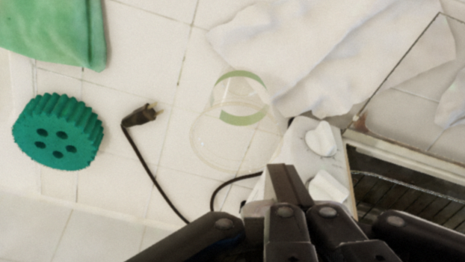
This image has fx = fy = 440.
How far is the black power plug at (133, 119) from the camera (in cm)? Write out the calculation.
Real size ≈ 4.5 cm
Edge pixels: (123, 126), (153, 109)
Size in pixels = √((153 - 123)² + (126 - 109)²) = 34 px
Depth = focal length × real size / size in pixels = 440 × 4.5 / 34 = 58.2 cm
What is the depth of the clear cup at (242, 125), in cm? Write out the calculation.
Real size ≈ 10.2 cm
Edge pixels: (218, 170), (265, 85)
Size in pixels = √((265 - 218)² + (170 - 85)²) = 97 px
Depth = focal length × real size / size in pixels = 440 × 10.2 / 97 = 46.3 cm
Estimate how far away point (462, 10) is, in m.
0.438
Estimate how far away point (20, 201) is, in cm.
67.5
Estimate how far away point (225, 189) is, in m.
0.652
